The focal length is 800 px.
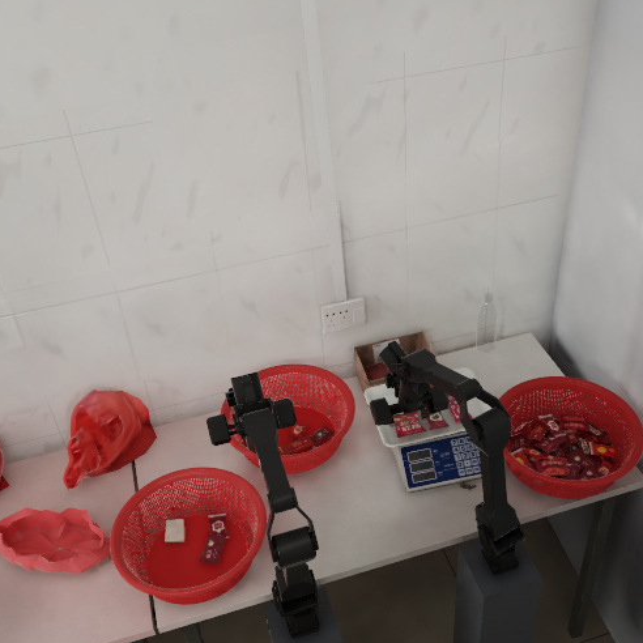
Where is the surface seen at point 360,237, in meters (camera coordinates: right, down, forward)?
(0.099, -0.215, 2.035)

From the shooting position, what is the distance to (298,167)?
1.874 meters

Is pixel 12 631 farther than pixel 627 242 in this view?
No

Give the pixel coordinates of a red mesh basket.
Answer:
(133, 553)

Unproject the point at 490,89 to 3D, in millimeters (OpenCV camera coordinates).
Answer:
(401, -549, 1890)

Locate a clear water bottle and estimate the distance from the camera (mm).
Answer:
(488, 323), 2244 mm

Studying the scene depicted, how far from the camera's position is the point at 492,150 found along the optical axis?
6.532 ft

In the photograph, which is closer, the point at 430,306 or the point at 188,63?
the point at 188,63

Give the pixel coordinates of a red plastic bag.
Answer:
[122,420]

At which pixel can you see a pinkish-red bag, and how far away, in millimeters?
(20, 537), 1926 millimeters

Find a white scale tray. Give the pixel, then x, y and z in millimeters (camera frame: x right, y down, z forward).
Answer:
(388, 438), at (168, 292, 1976)

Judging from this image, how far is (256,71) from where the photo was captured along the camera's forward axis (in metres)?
1.714

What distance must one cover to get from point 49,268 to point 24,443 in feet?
1.798

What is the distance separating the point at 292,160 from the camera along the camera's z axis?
185.8 centimetres

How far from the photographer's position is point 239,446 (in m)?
1.951

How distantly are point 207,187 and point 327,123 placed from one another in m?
0.310

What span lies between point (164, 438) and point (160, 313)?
14.48 inches

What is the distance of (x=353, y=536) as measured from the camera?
185.3cm

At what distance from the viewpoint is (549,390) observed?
205.9cm

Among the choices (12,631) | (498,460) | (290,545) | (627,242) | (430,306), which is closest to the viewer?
(290,545)

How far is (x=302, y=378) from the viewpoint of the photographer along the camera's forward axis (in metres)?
2.174

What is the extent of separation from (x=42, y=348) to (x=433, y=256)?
1023 millimetres
